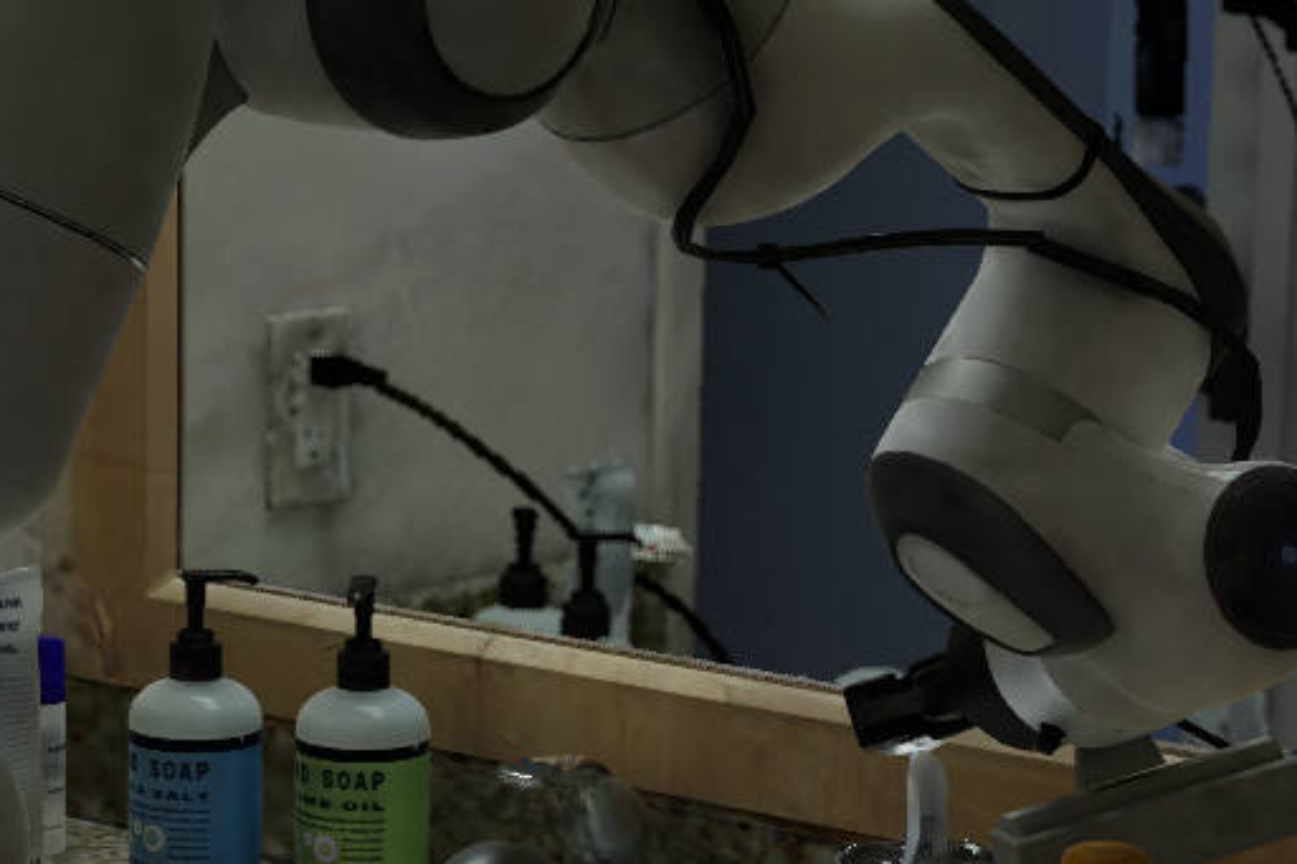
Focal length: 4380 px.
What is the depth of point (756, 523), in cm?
214.9
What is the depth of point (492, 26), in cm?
133.6
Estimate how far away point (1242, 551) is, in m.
1.61
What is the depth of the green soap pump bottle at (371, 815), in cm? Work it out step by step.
Real span ~ 6.6 cm
Opposite edges: (296, 814), (427, 817)
Apparent span = sqrt((427 - 296)**2 + (817 - 814)**2) = 131 px
Distance from the camera = focal length * real span / apparent span = 4380 * 6.6 / 131 = 220.7 cm
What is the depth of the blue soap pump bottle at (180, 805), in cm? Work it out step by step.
Real span ~ 6.6 cm
Opposite edges: (129, 805), (260, 805)
Apparent span = 260 - 129 = 131 px
Distance from the camera = focal length * real span / apparent span = 4380 * 6.6 / 131 = 220.7 cm
